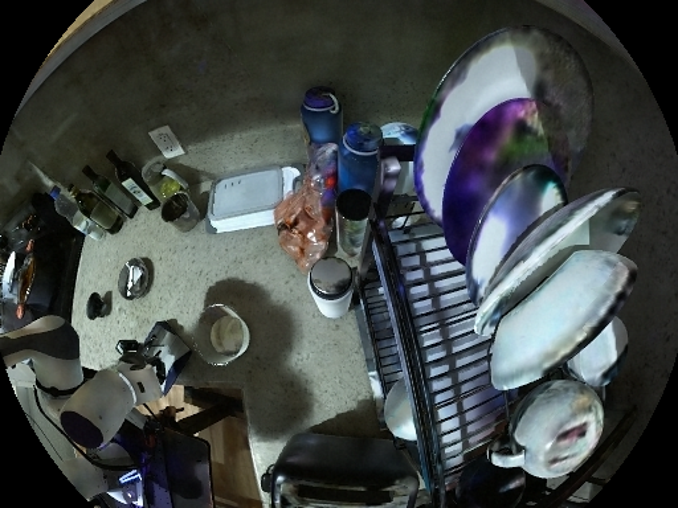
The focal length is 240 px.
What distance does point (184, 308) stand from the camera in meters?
0.538

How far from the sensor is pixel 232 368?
48.8 cm

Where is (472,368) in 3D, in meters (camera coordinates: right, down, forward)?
(0.163, 0.140, 0.244)

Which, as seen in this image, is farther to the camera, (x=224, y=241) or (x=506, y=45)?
(x=224, y=241)

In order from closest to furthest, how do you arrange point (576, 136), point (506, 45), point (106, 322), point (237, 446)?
point (506, 45) < point (576, 136) < point (106, 322) < point (237, 446)

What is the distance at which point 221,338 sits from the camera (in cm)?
49.7

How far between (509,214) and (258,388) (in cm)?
56.2

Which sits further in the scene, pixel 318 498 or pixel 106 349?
pixel 106 349

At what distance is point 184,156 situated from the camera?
0.570 meters

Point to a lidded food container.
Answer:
[228,192]

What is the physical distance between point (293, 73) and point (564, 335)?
0.601 m

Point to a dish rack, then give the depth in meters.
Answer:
(445, 500), 0.131 meters

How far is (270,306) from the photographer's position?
0.547 m

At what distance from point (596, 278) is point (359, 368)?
1.570 feet

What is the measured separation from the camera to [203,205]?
65.5cm

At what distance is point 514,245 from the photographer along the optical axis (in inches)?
8.37

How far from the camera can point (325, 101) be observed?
0.424 m

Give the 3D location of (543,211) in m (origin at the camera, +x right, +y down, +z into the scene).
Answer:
(0.228, -0.048, 0.201)

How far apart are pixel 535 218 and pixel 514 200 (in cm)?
4.9

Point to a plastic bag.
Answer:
(298, 224)
